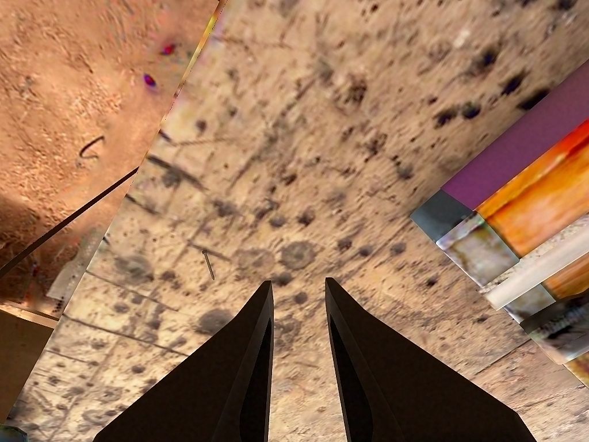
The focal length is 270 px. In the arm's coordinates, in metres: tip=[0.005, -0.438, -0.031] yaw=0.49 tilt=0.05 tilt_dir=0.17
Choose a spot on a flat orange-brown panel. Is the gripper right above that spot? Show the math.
Flat orange-brown panel: pixel (517, 170)
Spot straight below the gripper: (290, 228)
Error right in the picture ≈ 0.104 m
Error up in the picture ≈ 0.036 m
Picture right, in the arm's axes = (cos(yaw), sin(yaw)) = (cos(0.49), sin(0.49)) = (0.882, 0.471)
Picture up, in the arm's axes = (-sin(yaw), cos(yaw)) = (-0.471, 0.882)
Move = error right × picture right + error up × picture up = 0.104 × (0.882, 0.471) + 0.036 × (-0.471, 0.882) = (0.075, 0.081) m
Goal = tip + move = (0.005, -0.438) + (0.075, 0.081) = (0.080, -0.357) m
Distance to move = √(0.075² + 0.081²) = 0.110 m
Lined up (within 0.02 m)? 0.110 ≥ 0.02, so no
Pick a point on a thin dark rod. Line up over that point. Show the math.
Thin dark rod: pixel (79, 212)
Spot straight below the gripper: (290, 228)
Error right in the picture ≈ -0.268 m
Error up in the picture ≈ -0.065 m (measured parallel to the ground, though from here the point appears above the landing spot)
Picture right, in the arm's axes = (cos(yaw), sin(yaw)) = (cos(0.49), sin(0.49)) = (0.882, 0.471)
Picture up, in the arm's axes = (-sin(yaw), cos(yaw)) = (-0.471, 0.882)
Move = error right × picture right + error up × picture up = -0.268 × (0.882, 0.471) + (-0.065) × (-0.471, 0.882) = (-0.206, -0.184) m
Goal = tip + move = (0.005, -0.438) + (-0.206, -0.184) = (-0.201, -0.622) m
Distance to move = √((-0.206)² + (-0.184)²) = 0.276 m
Lined up before moving (within 0.02 m)? 0.276 ≥ 0.02, so no
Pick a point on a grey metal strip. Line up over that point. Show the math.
Grey metal strip: pixel (503, 288)
Spot straight below the gripper: (290, 228)
Error right in the picture ≈ 0.112 m
Error up in the picture ≈ -0.028 m
Picture right, in the arm's axes = (cos(yaw), sin(yaw)) = (cos(0.49), sin(0.49)) = (0.882, 0.471)
Picture up, in the arm's axes = (-sin(yaw), cos(yaw)) = (-0.471, 0.882)
Move = error right × picture right + error up × picture up = 0.112 × (0.882, 0.471) + (-0.028) × (-0.471, 0.882) = (0.112, 0.028) m
Goal = tip + move = (0.005, -0.438) + (0.112, 0.028) = (0.117, -0.410) m
Distance to move = √(0.112² + 0.028²) = 0.115 m
Lined up before moving (within 0.02 m)? 0.115 ≥ 0.02, so no
